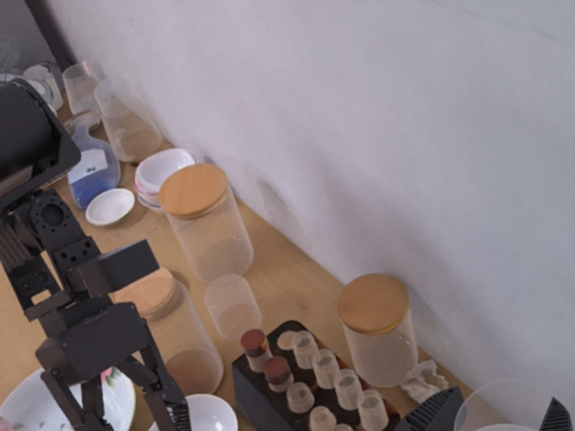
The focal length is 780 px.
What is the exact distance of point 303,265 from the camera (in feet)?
3.807

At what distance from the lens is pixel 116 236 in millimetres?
1301

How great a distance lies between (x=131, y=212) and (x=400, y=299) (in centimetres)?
59.3

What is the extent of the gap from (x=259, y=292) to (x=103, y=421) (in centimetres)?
49.4

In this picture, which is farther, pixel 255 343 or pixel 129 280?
pixel 255 343

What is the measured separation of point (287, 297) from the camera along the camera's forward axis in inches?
44.23

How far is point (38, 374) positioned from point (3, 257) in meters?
0.418

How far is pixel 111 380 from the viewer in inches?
41.48

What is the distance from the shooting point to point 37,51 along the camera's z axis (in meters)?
1.632

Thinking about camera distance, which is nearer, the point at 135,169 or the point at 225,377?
the point at 225,377

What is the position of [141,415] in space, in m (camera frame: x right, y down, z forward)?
(-0.194, 0.266, 1.036)

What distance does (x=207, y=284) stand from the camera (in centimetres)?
117.7

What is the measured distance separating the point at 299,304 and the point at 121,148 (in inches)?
19.04

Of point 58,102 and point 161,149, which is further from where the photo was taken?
point 58,102

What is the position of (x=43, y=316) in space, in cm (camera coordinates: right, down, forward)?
(-21.4, 8.9, 68.6)

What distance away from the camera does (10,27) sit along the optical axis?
1.574 metres

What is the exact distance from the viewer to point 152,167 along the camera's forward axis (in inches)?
51.62
